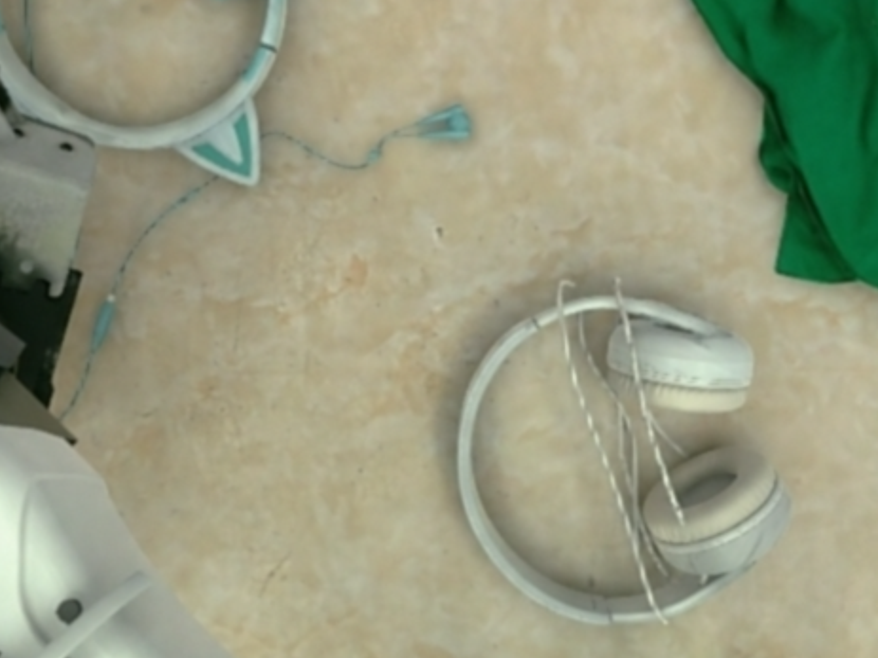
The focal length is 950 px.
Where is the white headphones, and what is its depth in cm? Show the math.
Location: (721, 488)
Opposite edges: (485, 356), (709, 597)
Size in pixels = √((709 - 485)² + (597 - 356)²) = 329 px
True size ≈ 19.1 cm
Distance from the camera = focal length · true size / size in pixels = 950 · 19.1 / 329 = 55.2 cm
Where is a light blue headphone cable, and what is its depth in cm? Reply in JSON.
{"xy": [457, 131], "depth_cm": 58.4}
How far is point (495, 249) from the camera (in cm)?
59.3
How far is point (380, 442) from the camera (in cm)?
58.2
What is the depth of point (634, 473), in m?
0.592
